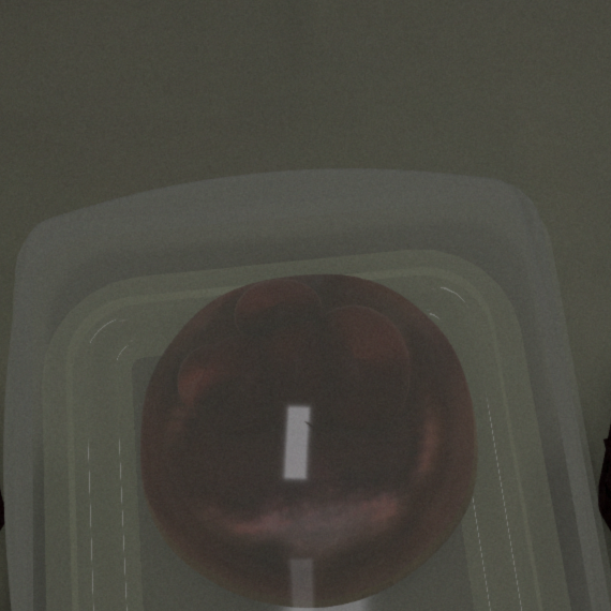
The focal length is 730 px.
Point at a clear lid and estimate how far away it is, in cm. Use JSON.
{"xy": [255, 585], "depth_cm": 5.7}
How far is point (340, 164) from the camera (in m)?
0.115
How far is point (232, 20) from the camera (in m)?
0.121
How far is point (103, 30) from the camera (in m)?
0.120
